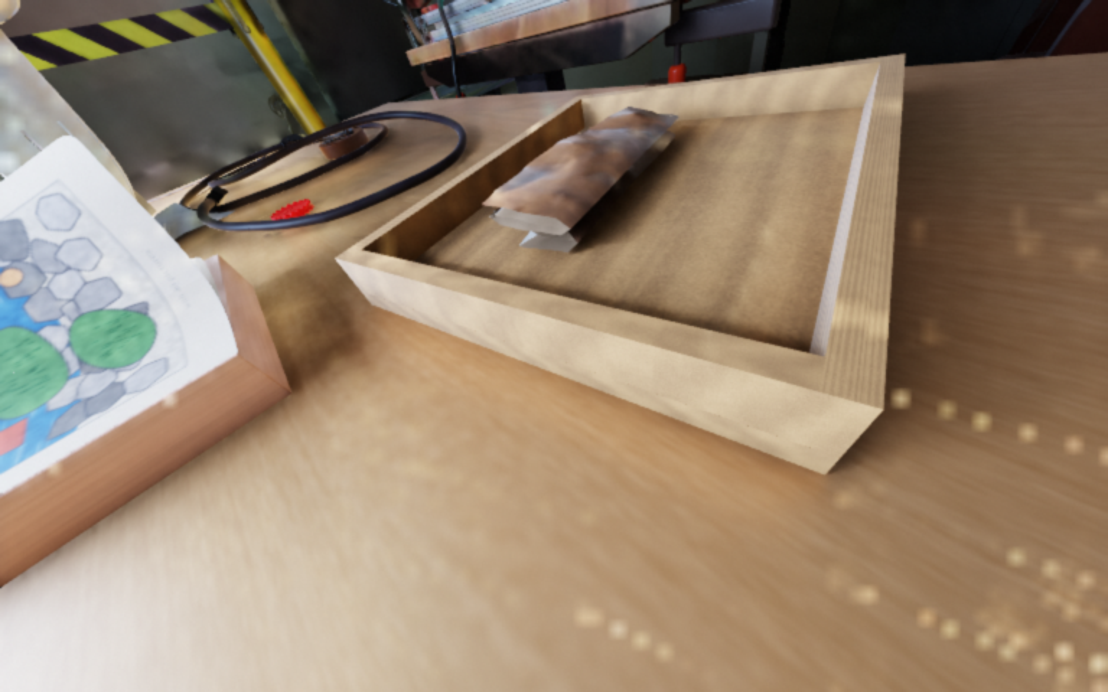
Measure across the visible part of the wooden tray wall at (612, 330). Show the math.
True span ≈ 12.4 cm
Endpoints: (411, 260), (872, 421)
Span in the image = sqrt((872 - 411)^2 + (421 - 260)^2) = 488 px
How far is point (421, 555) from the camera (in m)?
0.07
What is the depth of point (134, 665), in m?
0.07
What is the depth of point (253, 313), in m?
0.16
